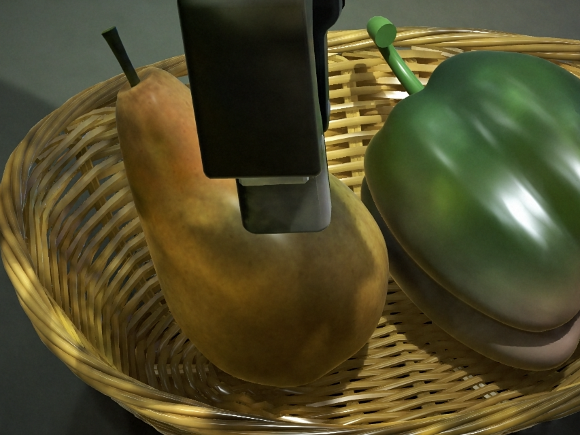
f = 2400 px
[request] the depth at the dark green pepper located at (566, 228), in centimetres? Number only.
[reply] 68.1
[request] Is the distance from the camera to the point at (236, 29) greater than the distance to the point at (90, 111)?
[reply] no
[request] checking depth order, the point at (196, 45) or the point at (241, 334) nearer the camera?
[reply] point at (196, 45)
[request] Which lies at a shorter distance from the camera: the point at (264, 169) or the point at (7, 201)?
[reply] point at (264, 169)
